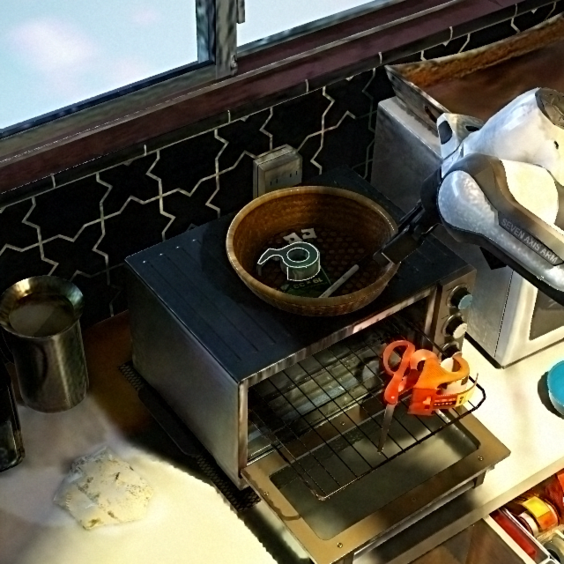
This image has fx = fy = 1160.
Query: So how far away from us is the metal container at (36,331) in this picture?
Result: About 1.83 m.
Query: Is the orange tape dispenser at (434,376) in front of point (495,35), as seen from the camera?
Result: Yep.
Query: From the metal container at (36,331), how far is the scissors at (400,389)?
Result: About 0.58 m.
Query: How far is the scissors at (400,389) from where the picture was taken?
Result: About 1.67 m.
Query: If you measured from the camera, would point (208,325) or point (152,197) be closer?
Result: Point (208,325).
